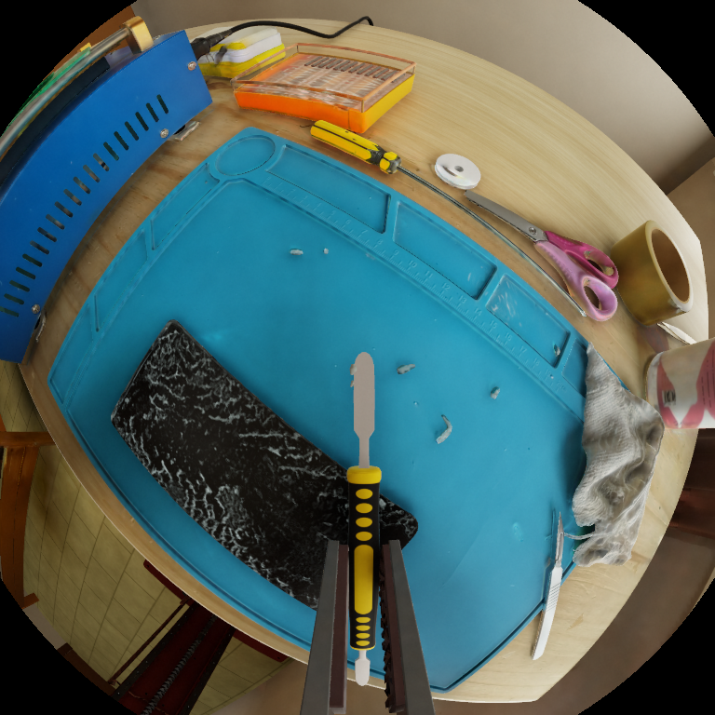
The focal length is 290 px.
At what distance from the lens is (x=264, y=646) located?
55.9 centimetres

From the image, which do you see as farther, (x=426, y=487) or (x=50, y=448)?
(x=50, y=448)

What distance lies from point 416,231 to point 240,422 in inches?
5.11

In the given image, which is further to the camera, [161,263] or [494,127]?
[494,127]

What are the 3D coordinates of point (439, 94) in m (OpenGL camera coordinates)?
(0.073, 0.233, -0.173)

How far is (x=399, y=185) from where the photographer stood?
0.151m

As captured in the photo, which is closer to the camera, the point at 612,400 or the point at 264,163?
the point at 612,400

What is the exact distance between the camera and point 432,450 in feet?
0.407

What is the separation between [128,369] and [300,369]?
102mm

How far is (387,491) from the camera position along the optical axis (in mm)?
121

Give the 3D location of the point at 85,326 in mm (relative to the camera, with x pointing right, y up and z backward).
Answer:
(-180, 21, -130)

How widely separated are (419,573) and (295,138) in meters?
0.274

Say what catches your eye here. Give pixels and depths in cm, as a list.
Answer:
- orange container [368,88]: 13.1 cm
- white disc [455,177]: 14.7 cm
- pink handled scissors [567,263]: 13.5 cm
- yellow-black handled scraper [362,639]: 7.3 cm
- black phone [269,487]: 11.6 cm
- rag [609,471]: 10.5 cm

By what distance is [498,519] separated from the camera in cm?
11.8

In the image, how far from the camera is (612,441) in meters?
0.111

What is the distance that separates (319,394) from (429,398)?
0.050 metres

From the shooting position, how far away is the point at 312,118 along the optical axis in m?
0.158

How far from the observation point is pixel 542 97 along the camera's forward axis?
0.188 metres
